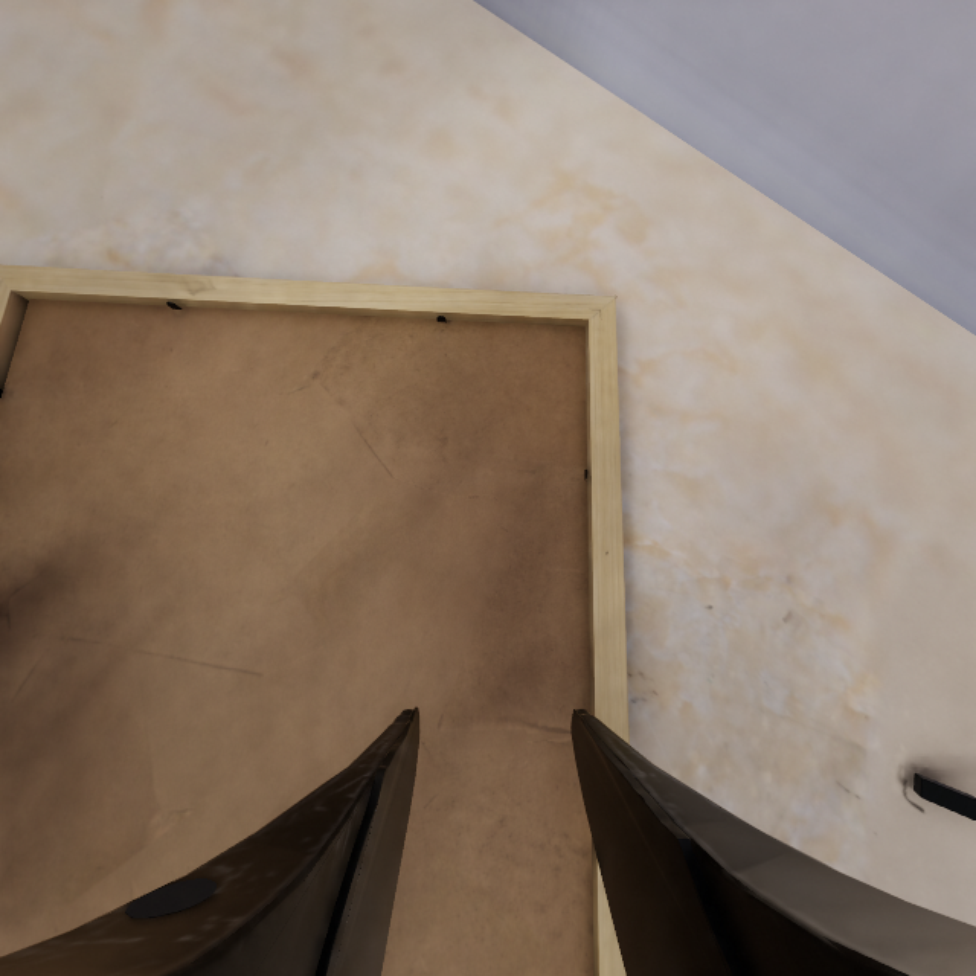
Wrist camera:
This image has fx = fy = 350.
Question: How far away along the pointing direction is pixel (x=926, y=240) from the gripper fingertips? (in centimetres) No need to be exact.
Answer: 21 cm

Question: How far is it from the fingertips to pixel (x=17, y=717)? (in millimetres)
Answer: 222 mm

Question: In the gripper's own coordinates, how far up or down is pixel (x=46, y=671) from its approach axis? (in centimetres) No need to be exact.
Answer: 4 cm down

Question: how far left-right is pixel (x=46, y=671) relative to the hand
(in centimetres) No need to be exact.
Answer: 21 cm left

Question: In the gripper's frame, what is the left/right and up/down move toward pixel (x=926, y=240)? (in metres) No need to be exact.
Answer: 0.29 m right, 0.16 m up

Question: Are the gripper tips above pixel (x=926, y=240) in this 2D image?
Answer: no

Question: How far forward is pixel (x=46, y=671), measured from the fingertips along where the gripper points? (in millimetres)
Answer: 38 mm

